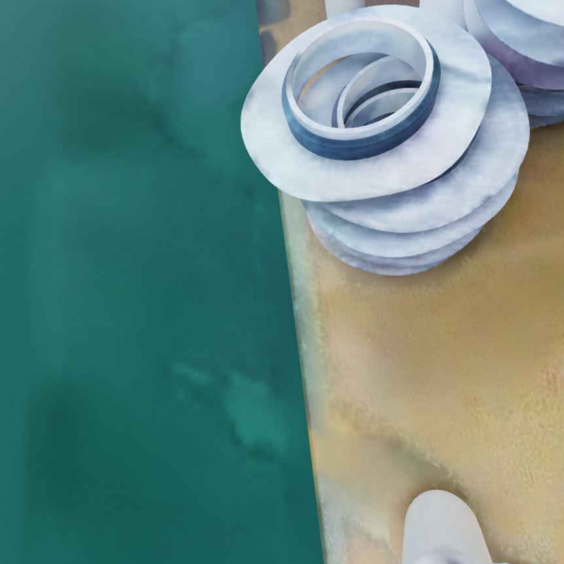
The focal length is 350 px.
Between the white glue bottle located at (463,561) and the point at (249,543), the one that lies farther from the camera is the point at (249,543).
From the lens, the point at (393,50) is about 16.7 centimetres away.
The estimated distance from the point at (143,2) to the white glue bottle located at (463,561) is 51.2 centimetres.
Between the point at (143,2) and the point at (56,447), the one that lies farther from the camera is the point at (143,2).
